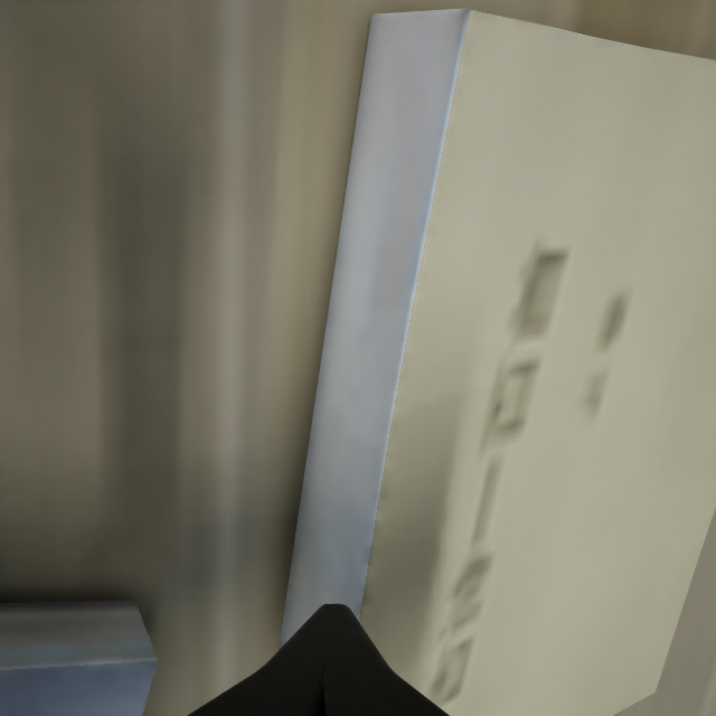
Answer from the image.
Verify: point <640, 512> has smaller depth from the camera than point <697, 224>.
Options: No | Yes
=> No
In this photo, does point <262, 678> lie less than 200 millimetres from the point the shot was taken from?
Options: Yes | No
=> Yes
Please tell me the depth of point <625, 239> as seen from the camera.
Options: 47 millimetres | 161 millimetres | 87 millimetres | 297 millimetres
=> 161 millimetres
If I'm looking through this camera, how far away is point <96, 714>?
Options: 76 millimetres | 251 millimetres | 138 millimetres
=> 138 millimetres
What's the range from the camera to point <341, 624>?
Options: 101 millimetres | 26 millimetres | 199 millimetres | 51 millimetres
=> 101 millimetres
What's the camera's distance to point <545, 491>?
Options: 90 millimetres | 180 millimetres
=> 180 millimetres
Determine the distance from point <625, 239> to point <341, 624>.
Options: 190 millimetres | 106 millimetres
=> 106 millimetres
